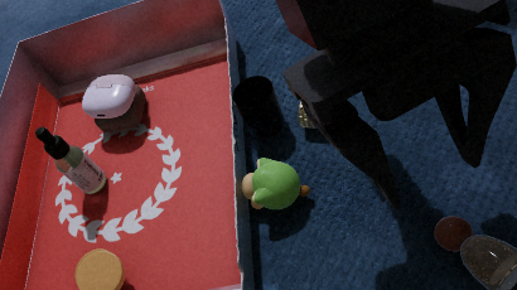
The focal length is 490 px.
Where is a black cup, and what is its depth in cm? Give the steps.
Location: (247, 92)
Opposite edges: (245, 78), (274, 134)
Apparent size = √((274 - 245)² + (134 - 78)²) = 63 px
Actual size ≈ 5.5 cm
Depth = focal length · actual size / apparent size = 490 · 5.5 / 63 = 42.8 cm
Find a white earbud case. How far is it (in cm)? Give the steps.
Location: (109, 93)
Opposite edges: (83, 96), (134, 96)
Apparent size = 134 - 83 = 51 px
Actual size ≈ 5.1 cm
Depth = focal length · actual size / apparent size = 490 · 5.1 / 51 = 49.0 cm
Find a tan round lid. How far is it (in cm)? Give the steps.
Location: (92, 271)
Opposite edges: (76, 275), (124, 275)
Apparent size = 124 - 76 = 48 px
Actual size ≈ 4.0 cm
Depth = focal length · actual size / apparent size = 490 · 4.0 / 48 = 40.8 cm
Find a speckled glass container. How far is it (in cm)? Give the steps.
Location: (506, 267)
Opposite edges: (477, 279), (505, 242)
Apparent size = √((505 - 477)² + (279 - 242)²) = 46 px
Actual size ≈ 2.9 cm
Depth = focal length · actual size / apparent size = 490 · 2.9 / 46 = 30.9 cm
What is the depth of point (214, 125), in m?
0.465
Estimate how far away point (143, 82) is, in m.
0.532
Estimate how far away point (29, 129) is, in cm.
50.8
